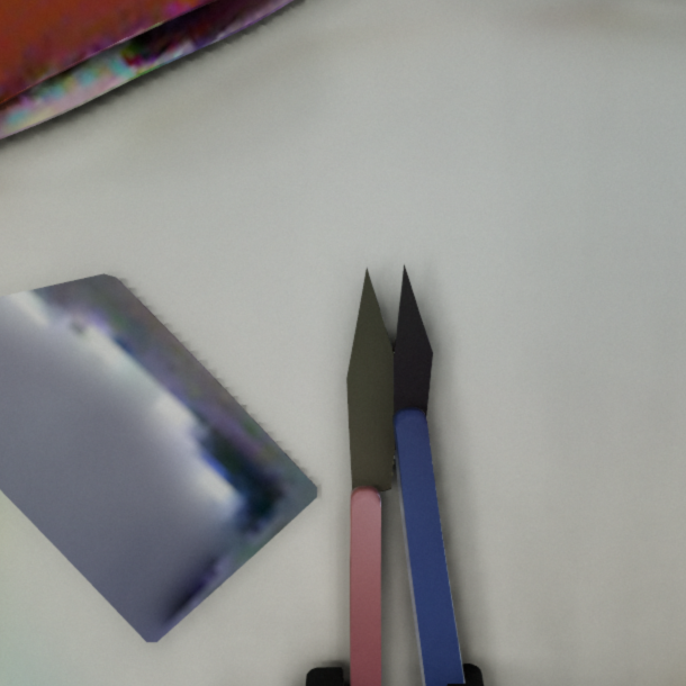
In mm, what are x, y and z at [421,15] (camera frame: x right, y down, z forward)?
(18, -74, 186)

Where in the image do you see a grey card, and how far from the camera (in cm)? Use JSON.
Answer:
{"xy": [73, 415], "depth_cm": 18.3}

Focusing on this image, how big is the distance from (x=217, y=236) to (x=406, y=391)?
0.182ft

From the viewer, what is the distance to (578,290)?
0.595 ft

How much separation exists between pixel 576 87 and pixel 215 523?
0.416ft

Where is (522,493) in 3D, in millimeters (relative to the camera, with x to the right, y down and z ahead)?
(40, 34, 179)

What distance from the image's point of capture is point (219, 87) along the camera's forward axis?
0.614 feet

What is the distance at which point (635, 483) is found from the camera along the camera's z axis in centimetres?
17.9

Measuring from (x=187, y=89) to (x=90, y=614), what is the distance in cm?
12.0

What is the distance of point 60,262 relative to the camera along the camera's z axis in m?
0.186

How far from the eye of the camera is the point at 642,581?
0.177 metres

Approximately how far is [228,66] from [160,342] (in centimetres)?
6.4

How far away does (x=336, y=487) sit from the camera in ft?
0.594

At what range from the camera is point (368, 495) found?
172 millimetres

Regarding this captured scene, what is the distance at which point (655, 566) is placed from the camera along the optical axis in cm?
17.7
